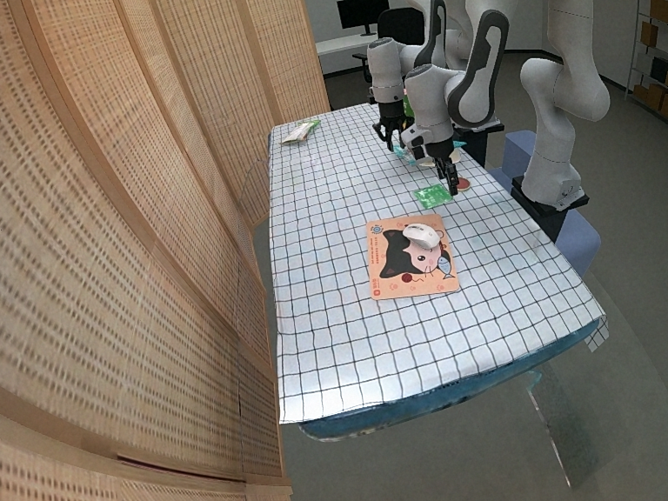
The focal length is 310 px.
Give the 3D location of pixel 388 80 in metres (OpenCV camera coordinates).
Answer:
(0.147, -0.459, 0.747)

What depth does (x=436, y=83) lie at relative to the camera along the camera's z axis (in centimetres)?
59.1

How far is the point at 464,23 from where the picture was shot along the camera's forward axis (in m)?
0.787

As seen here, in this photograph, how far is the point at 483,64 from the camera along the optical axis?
0.473 metres

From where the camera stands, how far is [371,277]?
72.7 cm

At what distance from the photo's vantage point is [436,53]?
67.0cm

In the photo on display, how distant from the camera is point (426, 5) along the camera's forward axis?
0.628 metres

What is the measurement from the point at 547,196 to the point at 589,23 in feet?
1.593

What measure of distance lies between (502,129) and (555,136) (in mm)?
532

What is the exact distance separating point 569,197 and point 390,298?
63.6cm

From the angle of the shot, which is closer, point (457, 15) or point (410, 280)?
point (410, 280)

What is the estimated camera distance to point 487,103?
0.516m

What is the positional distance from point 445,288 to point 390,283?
128 mm

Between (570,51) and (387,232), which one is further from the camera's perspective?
(387,232)

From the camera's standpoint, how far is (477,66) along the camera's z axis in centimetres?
47.9

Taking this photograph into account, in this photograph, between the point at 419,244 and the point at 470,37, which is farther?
the point at 470,37

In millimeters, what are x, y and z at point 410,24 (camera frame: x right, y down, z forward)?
(637, -1888, 2074)
